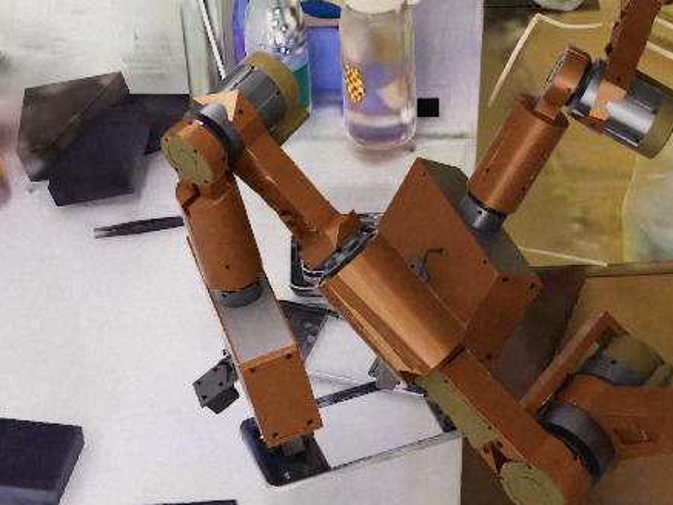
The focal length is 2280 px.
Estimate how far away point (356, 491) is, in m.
1.83
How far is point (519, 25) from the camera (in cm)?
242.7
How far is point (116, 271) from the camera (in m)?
2.06
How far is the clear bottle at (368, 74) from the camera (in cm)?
212.4
